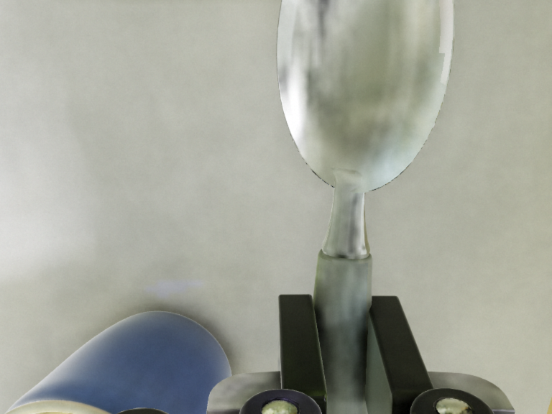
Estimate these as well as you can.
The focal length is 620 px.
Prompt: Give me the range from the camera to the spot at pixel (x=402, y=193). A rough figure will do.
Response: about 19 cm

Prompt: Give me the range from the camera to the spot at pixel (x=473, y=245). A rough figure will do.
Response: about 19 cm

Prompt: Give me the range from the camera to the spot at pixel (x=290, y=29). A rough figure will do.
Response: about 12 cm

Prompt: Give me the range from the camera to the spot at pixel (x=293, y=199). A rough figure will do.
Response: about 20 cm

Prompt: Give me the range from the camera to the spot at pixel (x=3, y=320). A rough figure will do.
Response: about 24 cm

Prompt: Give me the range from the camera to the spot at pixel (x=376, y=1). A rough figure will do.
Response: about 11 cm

